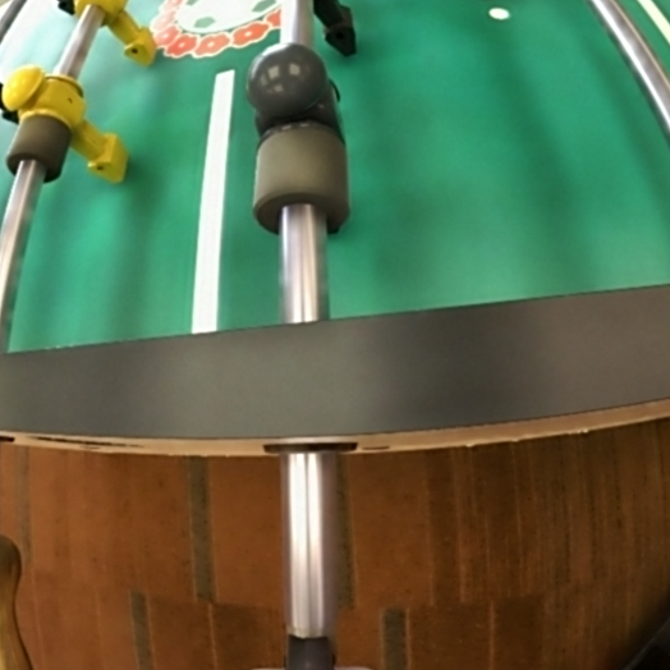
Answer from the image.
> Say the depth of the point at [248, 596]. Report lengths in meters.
0.886
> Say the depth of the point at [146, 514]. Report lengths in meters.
0.982
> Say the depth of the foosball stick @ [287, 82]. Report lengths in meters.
0.127
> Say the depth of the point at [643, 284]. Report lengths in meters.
0.190
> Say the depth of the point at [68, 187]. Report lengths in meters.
0.288
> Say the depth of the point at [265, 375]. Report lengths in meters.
0.101
